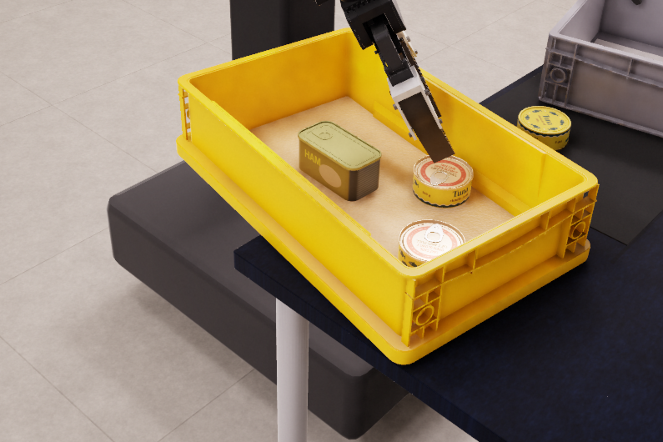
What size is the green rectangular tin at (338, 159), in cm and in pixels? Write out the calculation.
Actual size ≈ 11.8 cm
Edges: (297, 134), (378, 185)
Apparent size = √((378 − 297)² + (185 − 134)²) = 96 px
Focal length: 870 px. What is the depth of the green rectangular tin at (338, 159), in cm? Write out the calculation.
Distance from the camera = focal length × actual size ÷ apparent size = 870 × 11.8 ÷ 96 = 106.9 cm
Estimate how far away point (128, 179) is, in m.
2.338
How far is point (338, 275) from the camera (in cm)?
91.3
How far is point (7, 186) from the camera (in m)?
2.281
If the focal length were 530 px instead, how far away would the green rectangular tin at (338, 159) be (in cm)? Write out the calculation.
Distance from the camera = focal length × actual size ÷ apparent size = 530 × 11.8 ÷ 96 = 65.1 cm
